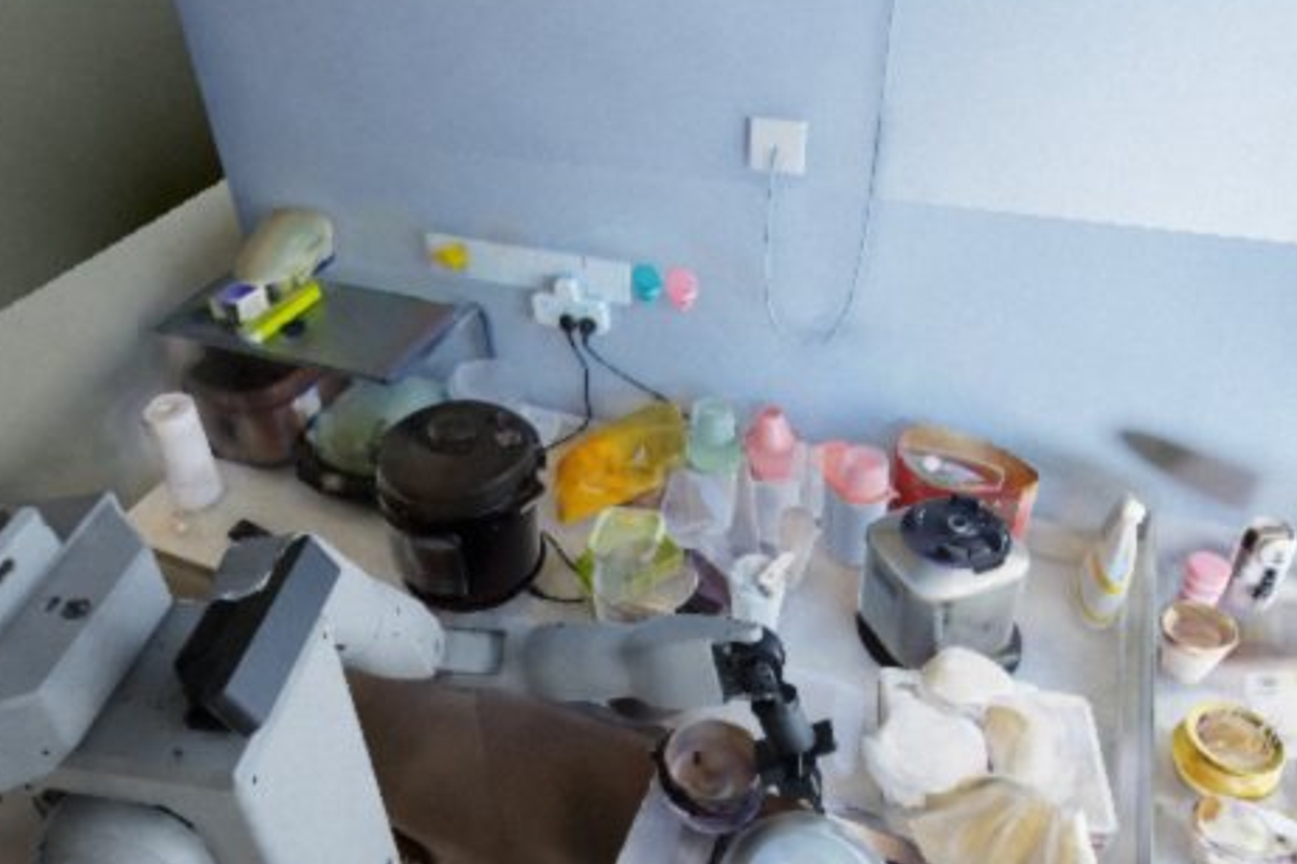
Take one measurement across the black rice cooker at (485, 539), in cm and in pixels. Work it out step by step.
True size ≈ 25.8 cm
Edges: (393, 565), (539, 524)
Size in pixels = √((539 - 393)² + (565 - 524)²) = 152 px
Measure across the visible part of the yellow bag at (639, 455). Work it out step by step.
True size ≈ 26.4 cm
Edges: (554, 481), (686, 441)
Size in pixels = √((686 - 554)² + (481 - 441)²) = 138 px
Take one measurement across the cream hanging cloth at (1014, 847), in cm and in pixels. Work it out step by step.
True size ≈ 19.0 cm
Edges: (919, 847), (1091, 847)
Size in pixels = 1091 - 919 = 172 px
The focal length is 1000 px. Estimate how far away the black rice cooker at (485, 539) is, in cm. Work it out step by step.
Depth = focal length × true size / size in pixels = 1000 × 25.8 / 152 = 169.7 cm
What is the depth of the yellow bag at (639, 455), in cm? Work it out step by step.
Depth = focal length × true size / size in pixels = 1000 × 26.4 / 138 = 191.3 cm
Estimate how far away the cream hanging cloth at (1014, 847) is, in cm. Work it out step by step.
Depth = focal length × true size / size in pixels = 1000 × 19.0 / 172 = 110.5 cm
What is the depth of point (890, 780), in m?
1.29
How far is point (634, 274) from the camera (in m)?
1.85
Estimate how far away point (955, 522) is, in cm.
151.2
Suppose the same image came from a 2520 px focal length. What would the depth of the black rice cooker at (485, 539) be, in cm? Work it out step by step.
Depth = focal length × true size / size in pixels = 2520 × 25.8 / 152 = 427.7 cm
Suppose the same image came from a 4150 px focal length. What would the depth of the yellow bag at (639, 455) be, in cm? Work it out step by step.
Depth = focal length × true size / size in pixels = 4150 × 26.4 / 138 = 793.9 cm
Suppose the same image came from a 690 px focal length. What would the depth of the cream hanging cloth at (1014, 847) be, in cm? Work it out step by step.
Depth = focal length × true size / size in pixels = 690 × 19.0 / 172 = 76.2 cm
